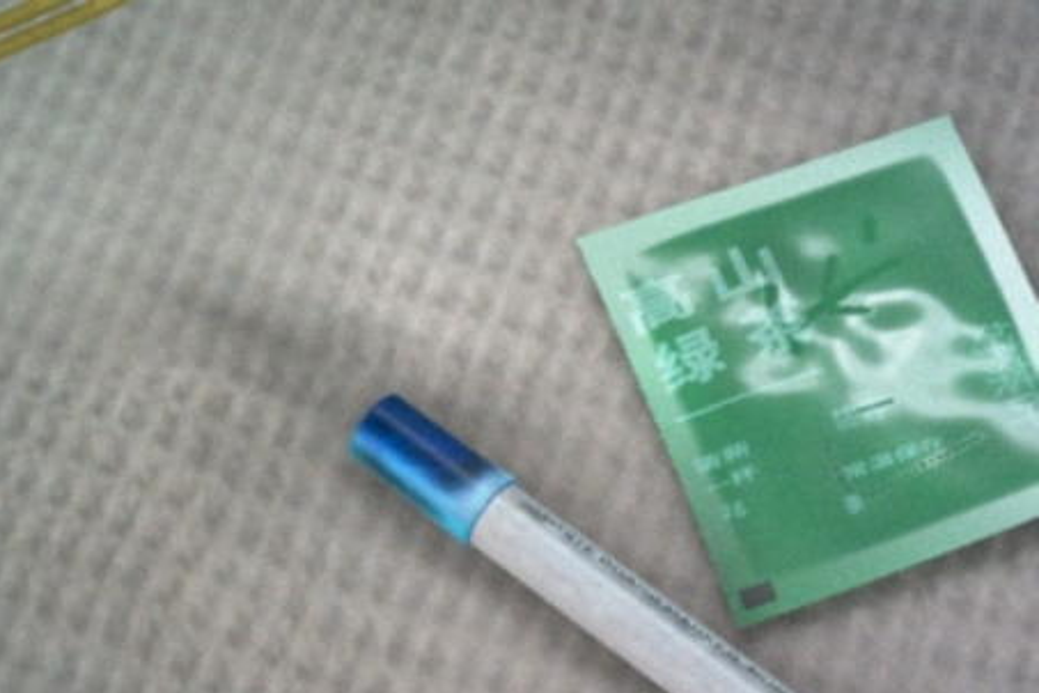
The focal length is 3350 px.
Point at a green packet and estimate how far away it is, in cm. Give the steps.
Location: (872, 393)
Endpoints: (663, 433), (1032, 291)
Size in the image = sqrt((1032 - 663)^2 + (433 - 291)^2) = 395 px
Physical size: about 8.4 cm
Distance from the camera = focal length * physical size / size in the image = 3350 * 8.4 / 395 = 71.2 cm
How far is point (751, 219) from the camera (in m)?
0.720
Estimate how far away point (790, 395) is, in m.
0.697
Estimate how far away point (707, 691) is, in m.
0.663
